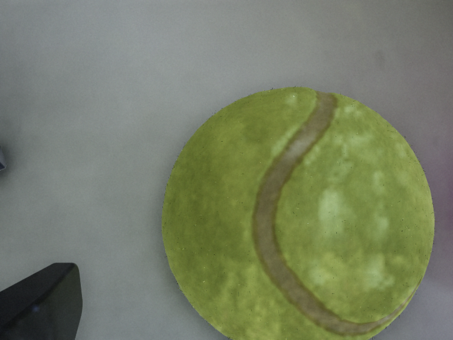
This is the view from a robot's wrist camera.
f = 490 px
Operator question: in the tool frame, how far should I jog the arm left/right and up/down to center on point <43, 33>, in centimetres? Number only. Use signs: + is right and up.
-7.5, +4.0
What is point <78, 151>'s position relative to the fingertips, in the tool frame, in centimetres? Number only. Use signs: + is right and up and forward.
-6.0, +0.7, +6.3
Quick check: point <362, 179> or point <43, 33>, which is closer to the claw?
point <362, 179>
